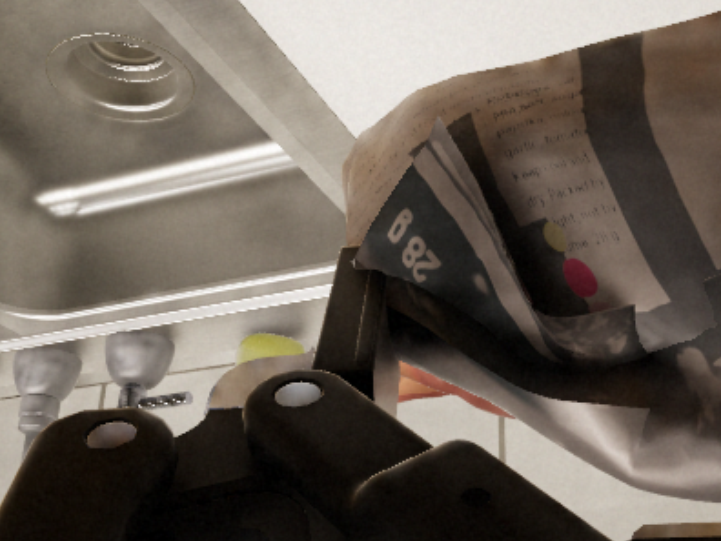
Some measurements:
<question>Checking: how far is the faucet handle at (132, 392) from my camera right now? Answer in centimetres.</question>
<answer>around 96.6 cm</answer>
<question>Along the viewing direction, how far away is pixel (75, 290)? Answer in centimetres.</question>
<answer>around 98.5 cm</answer>
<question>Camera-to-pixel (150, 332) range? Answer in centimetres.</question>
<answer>around 97.3 cm</answer>
